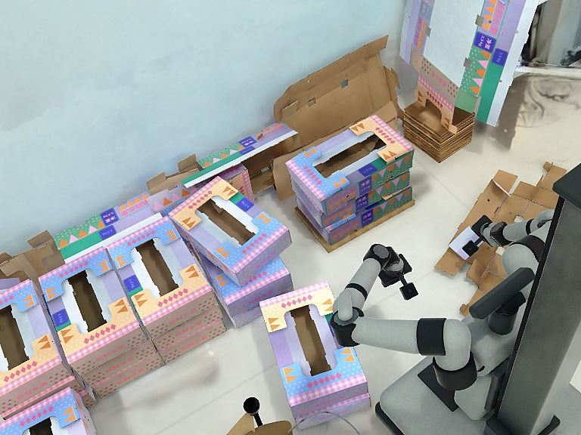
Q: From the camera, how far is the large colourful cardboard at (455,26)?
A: 2.36 m.
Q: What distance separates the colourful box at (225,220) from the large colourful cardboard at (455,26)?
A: 1.12 m.
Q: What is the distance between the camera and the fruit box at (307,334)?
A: 2.19 m.
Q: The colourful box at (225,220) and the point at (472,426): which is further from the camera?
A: The colourful box at (225,220).
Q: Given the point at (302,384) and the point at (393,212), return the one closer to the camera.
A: The point at (302,384).
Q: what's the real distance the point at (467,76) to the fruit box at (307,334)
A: 1.13 m.
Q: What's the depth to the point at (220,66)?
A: 2.41 m.
